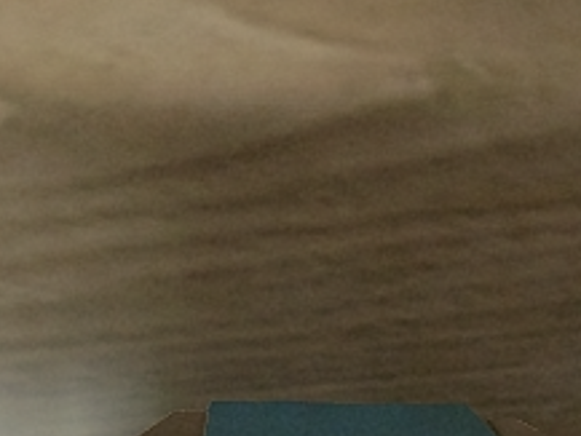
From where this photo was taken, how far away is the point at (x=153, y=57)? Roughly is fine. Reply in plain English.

I'd say 16 centimetres.

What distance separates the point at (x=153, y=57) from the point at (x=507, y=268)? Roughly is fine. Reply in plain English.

I get 7 centimetres.

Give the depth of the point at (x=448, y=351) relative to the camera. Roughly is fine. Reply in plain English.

Estimated at 16 centimetres.

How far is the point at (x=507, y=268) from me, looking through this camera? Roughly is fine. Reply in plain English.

It's 16 centimetres away.

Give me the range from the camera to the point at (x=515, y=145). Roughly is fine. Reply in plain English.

Maybe 16 centimetres.

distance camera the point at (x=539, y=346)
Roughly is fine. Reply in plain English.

Around 16 centimetres.

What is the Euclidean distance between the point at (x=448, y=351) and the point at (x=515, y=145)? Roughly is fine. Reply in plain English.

About 4 centimetres apart.

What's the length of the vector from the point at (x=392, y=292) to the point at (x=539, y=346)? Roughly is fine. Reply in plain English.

The distance is about 3 centimetres.

